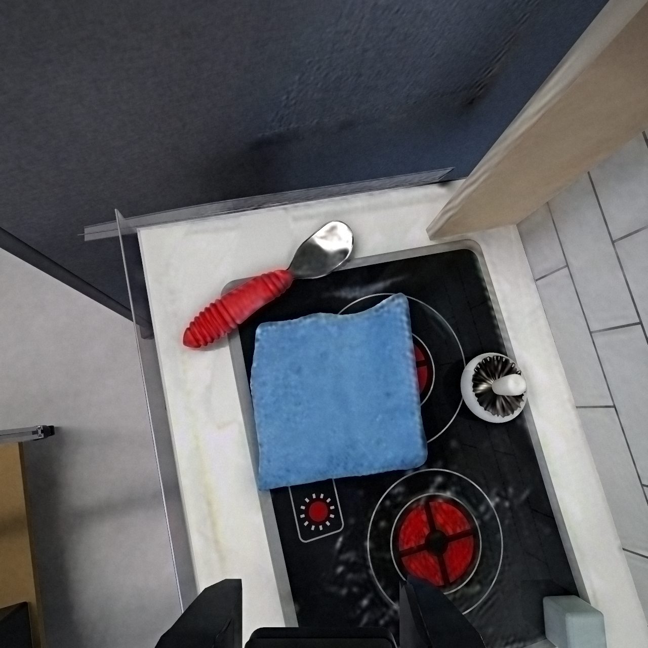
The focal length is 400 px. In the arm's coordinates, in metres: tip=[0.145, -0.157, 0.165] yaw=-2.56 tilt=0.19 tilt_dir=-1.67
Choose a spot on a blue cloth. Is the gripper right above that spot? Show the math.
Blue cloth: pixel (358, 391)
Spot straight below the gripper: (300, 514)
Gap right in the picture ≈ 0.037 m
Gap up in the picture ≈ 0.076 m
Picture right, in the arm's axes = (cos(yaw), sin(yaw)) = (cos(-2.56), sin(-2.56)) = (-0.836, -0.549)
Picture up, in the arm's axes = (-sin(yaw), cos(yaw)) = (0.549, -0.836)
Move = gap right × picture right + gap up × picture up = 0.037 × (-0.836, -0.549) + 0.076 × (0.549, -0.836) = (0.011, -0.084) m
New position = tip + move = (0.145, -0.157) + (0.011, -0.084) = (0.156, -0.241) m
Length of the move = √(0.011² + (-0.084)²) = 0.085 m
Lined up (within 0.02 m)? 0.085 ≥ 0.02, so no
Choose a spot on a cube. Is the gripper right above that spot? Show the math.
Cube: pixel (565, 612)
Spot straight below the gripper: (300, 514)
Gap right in the picture ≈ 0.159 m
Gap up in the picture ≈ -0.054 m
Picture right, in the arm's axes = (cos(yaw), sin(yaw)) = (cos(-2.56), sin(-2.56)) = (-0.836, -0.549)
Picture up, in the arm's axes = (-sin(yaw), cos(yaw)) = (0.549, -0.836)
Move = gap right × picture right + gap up × picture up = 0.159 × (-0.836, -0.549) + (-0.054) × (0.549, -0.836) = (-0.163, -0.042) m
New position = tip + move = (0.145, -0.157) + (-0.163, -0.042) = (-0.018, -0.199) m
Length of the move = √((-0.163)² + (-0.042)²) = 0.168 m
Lined up (within 0.02 m)? 0.168 ≥ 0.02, so no
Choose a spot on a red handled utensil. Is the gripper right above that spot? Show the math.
Red handled utensil: pixel (332, 237)
Spot straight below the gripper: (300, 514)
Gap right in the picture ≈ 0.020 m
Gap up in the picture ≈ 0.185 m
Picture right, in the arm's axes = (cos(yaw), sin(yaw)) = (cos(-2.56), sin(-2.56)) = (-0.836, -0.549)
Picture up, in the arm's axes = (-sin(yaw), cos(yaw)) = (0.549, -0.836)
Move = gap right × picture right + gap up × picture up = 0.020 × (-0.836, -0.549) + 0.185 × (0.549, -0.836) = (0.085, -0.166) m
New position = tip + move = (0.145, -0.157) + (0.085, -0.166) = (0.230, -0.323) m
Length of the move = √(0.085² + (-0.166)²) = 0.186 m
Lined up (within 0.02 m)? 0.186 ≥ 0.02, so no
